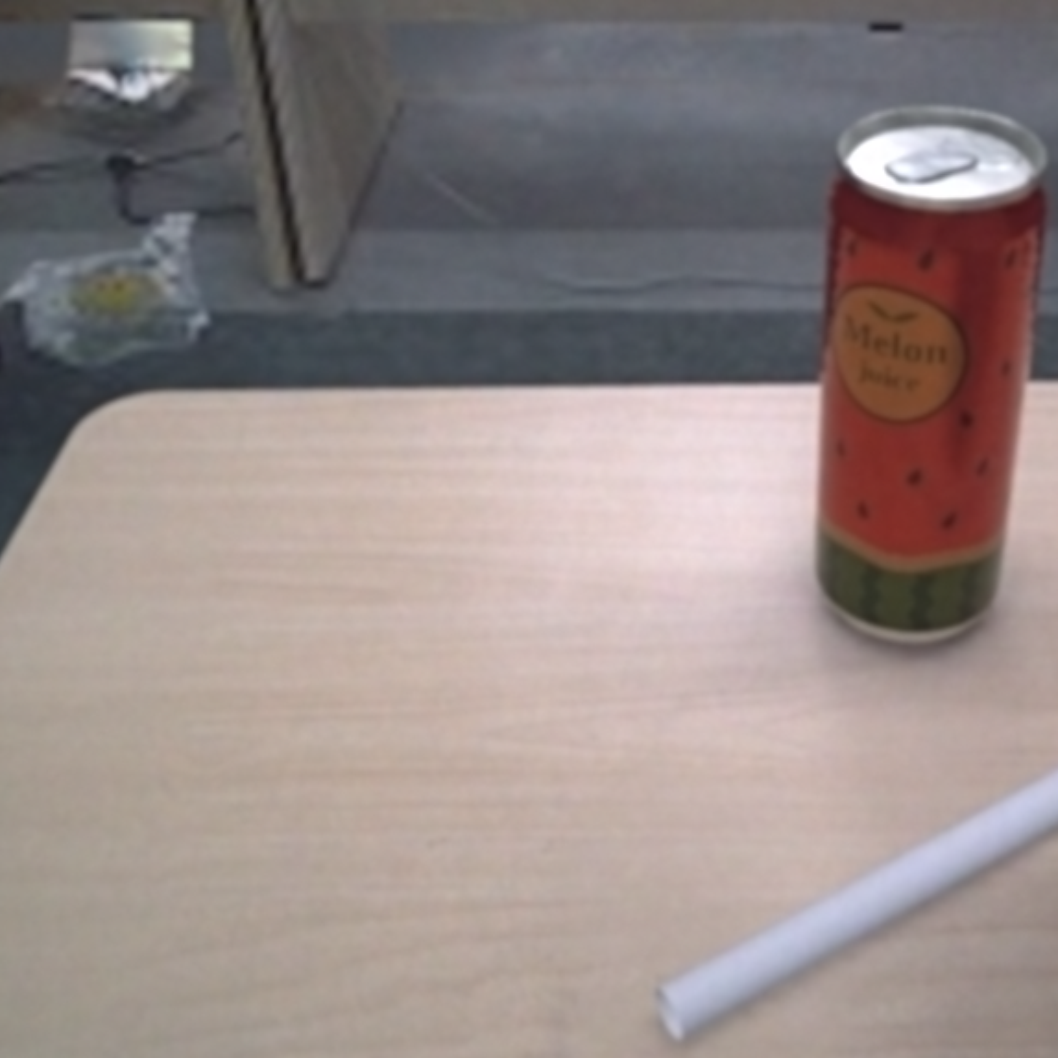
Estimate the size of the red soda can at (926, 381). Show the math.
Physical size: about 15.1 cm
Endpoints: (910, 642), (943, 109)
Apparent size = sqrt((943 - 910)^2 + (642 - 109)^2) = 534 px
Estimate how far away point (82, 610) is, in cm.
47.1
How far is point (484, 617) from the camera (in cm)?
46.5
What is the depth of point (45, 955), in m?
0.37
